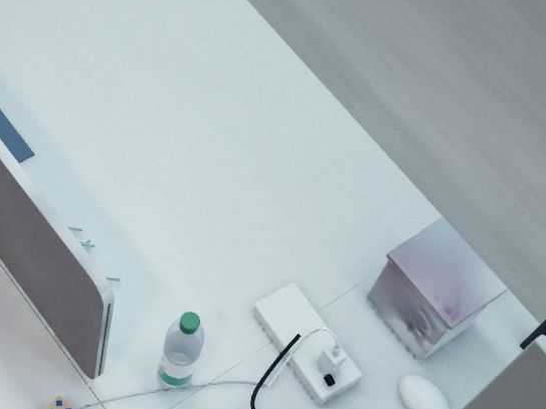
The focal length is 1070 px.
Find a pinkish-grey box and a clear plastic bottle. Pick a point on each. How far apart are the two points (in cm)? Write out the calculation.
Pinkish-grey box: at (423, 287), depth ≈ 167.0 cm
Clear plastic bottle: at (178, 345), depth ≈ 156.5 cm
Difference in the image plane ≈ 39.4 cm
Depth difference = 167.0 − 156.5 = 10.5 cm
Distance = √(difference in the image plane² + depth difference²) = √(39.4² + 10.5²) = 40.8 cm
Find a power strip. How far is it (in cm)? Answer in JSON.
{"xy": [332, 378], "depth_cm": 171.3}
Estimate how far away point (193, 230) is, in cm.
186.0
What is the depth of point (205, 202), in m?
1.887
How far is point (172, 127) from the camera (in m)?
1.949
